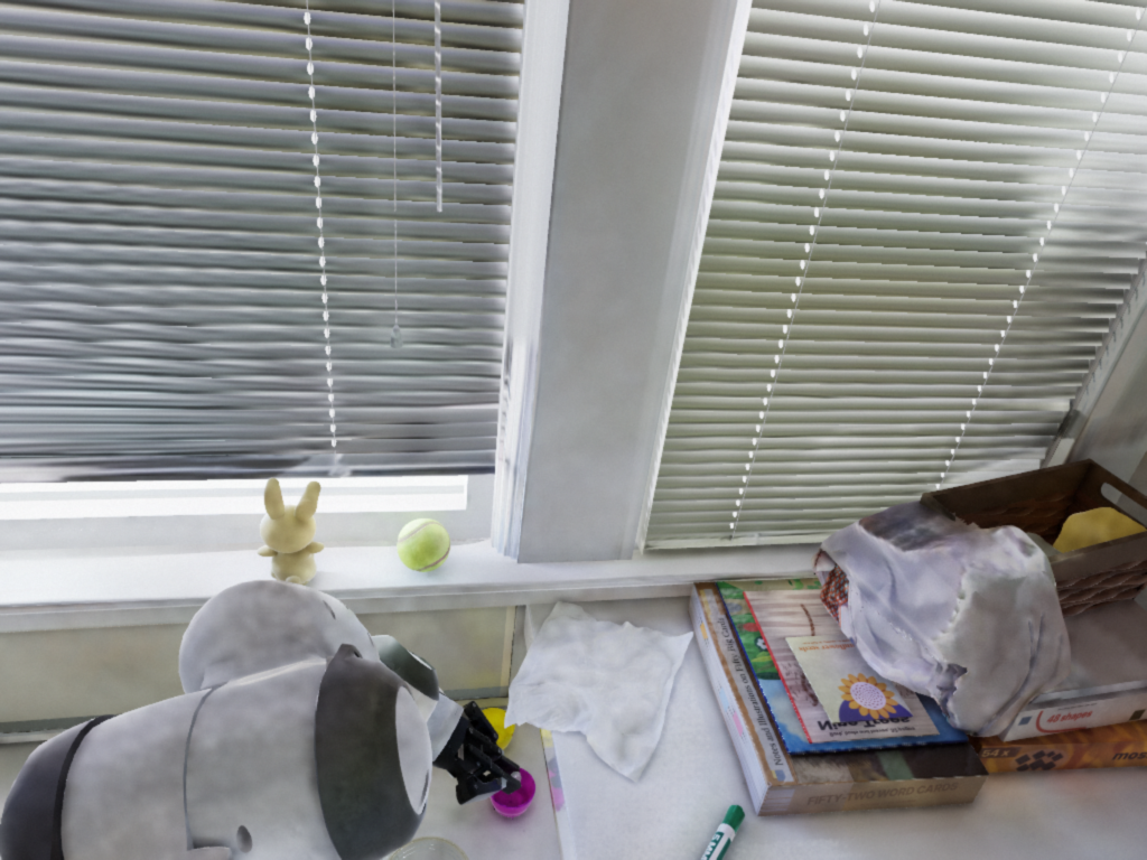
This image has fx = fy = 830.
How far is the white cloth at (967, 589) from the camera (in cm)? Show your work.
Real size: about 22.1 cm
Edge pixels: (874, 669), (1029, 537)
Size in the image = sqrt((1029 - 874)^2 + (669 - 537)^2) = 204 px
Depth = focal length * real size / size in the image = 830 * 22.1 / 204 = 89.9 cm
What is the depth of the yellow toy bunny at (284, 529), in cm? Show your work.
Real size: about 6.0 cm
Edge pixels: (259, 527), (315, 533)
Size in the image = sqrt((315 - 259)^2 + (533 - 527)^2) = 56 px
Depth = focal length * real size / size in the image = 830 * 6.0 / 56 = 88.9 cm
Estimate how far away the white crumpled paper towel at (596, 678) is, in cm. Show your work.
Real size: about 17.8 cm
Edge pixels: (528, 650), (666, 707)
Size in the image = sqrt((666 - 528)^2 + (707 - 650)^2) = 149 px
Depth = focal length * real size / size in the image = 830 * 17.8 / 149 = 99.2 cm
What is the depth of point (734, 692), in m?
0.94
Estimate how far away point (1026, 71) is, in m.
0.83
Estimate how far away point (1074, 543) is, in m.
1.01
